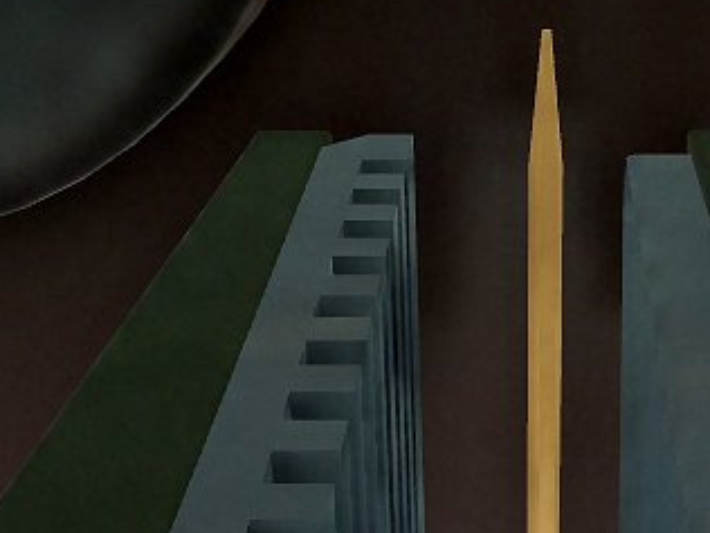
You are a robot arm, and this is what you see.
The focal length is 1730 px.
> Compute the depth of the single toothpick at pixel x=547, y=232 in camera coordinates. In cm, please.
Looks like 9.9cm.
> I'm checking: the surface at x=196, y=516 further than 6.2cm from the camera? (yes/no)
No.
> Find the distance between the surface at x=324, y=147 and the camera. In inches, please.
3.1in or so.
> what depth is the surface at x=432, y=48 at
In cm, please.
Looks like 9.9cm.
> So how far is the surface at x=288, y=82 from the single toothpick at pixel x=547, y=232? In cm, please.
Just about 1.7cm.
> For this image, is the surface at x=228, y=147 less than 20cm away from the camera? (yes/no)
Yes.
